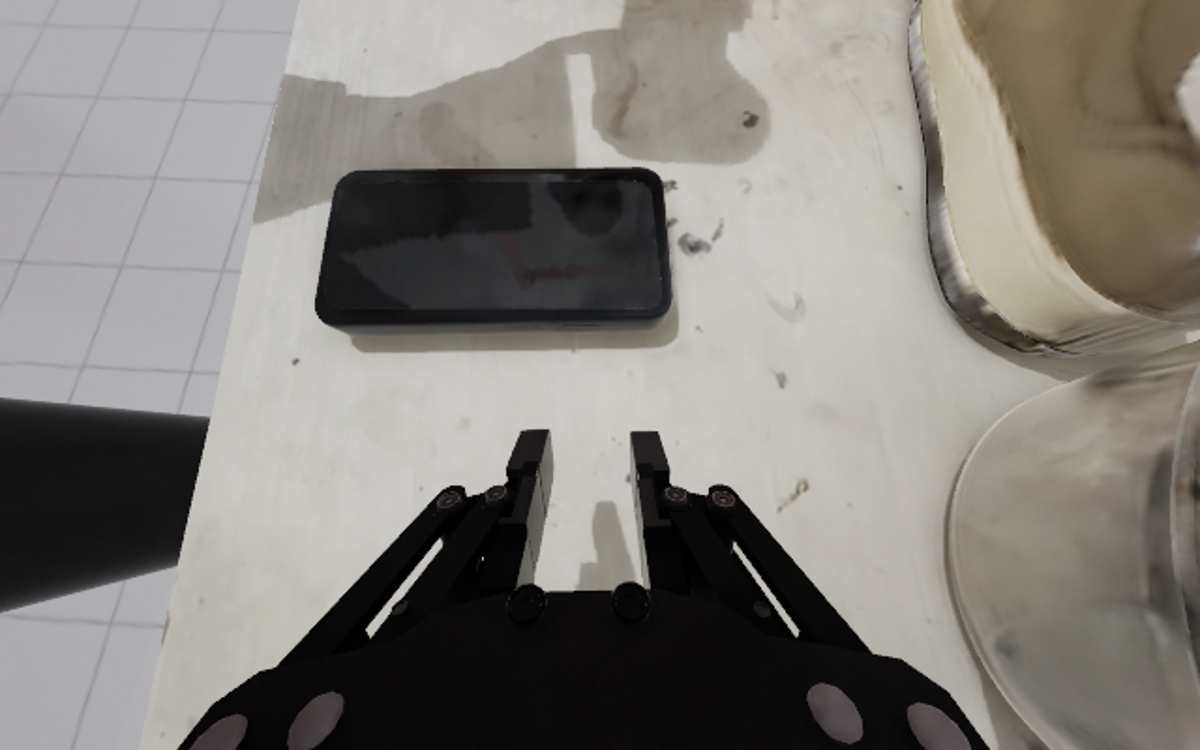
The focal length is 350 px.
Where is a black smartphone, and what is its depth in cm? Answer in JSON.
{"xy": [542, 224], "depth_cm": 16.6}
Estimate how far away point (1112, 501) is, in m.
0.096
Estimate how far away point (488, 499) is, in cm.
7.4
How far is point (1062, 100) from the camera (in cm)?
13.8
